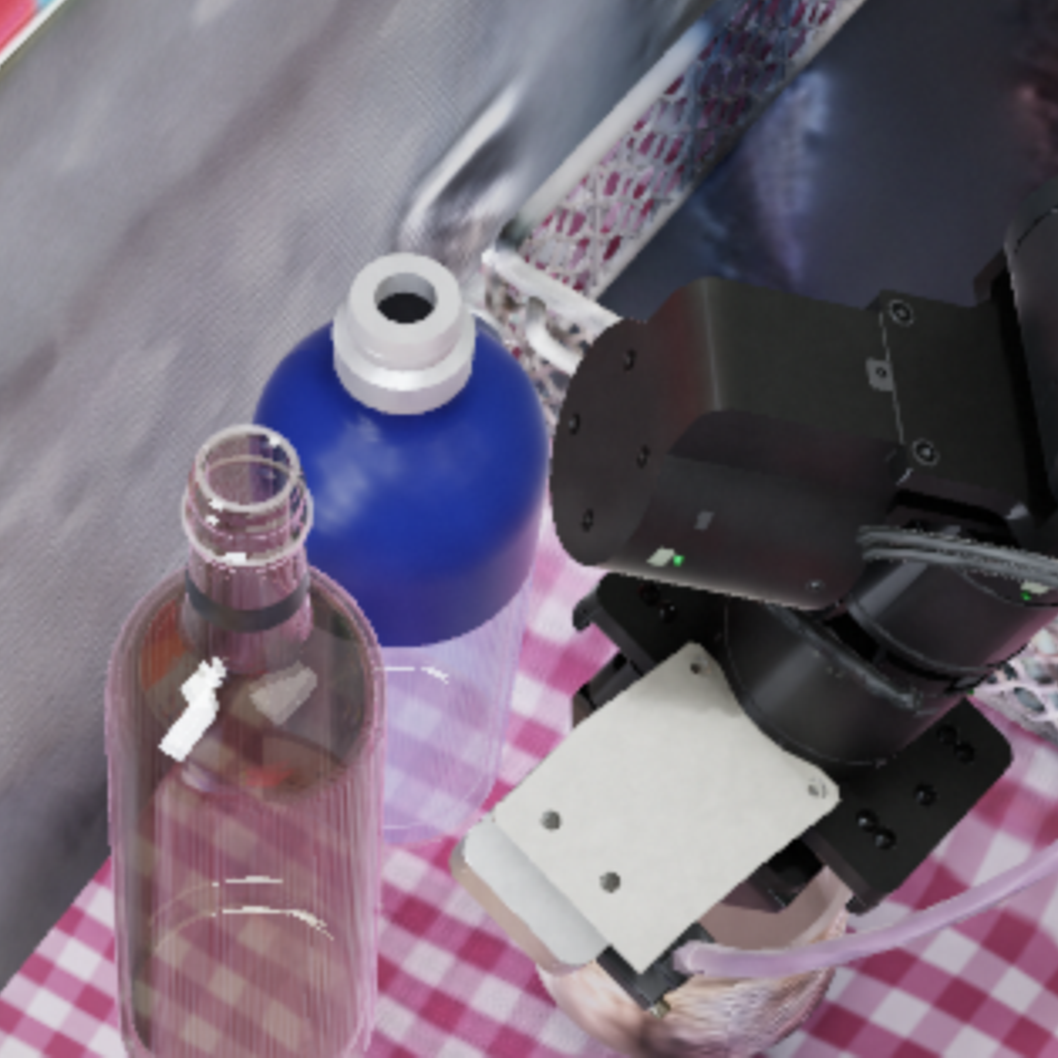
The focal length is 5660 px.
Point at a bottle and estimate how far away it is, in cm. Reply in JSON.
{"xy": [230, 709], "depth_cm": 144.6}
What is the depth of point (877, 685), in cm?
130.1
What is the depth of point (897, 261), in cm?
172.9
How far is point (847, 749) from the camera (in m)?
1.34
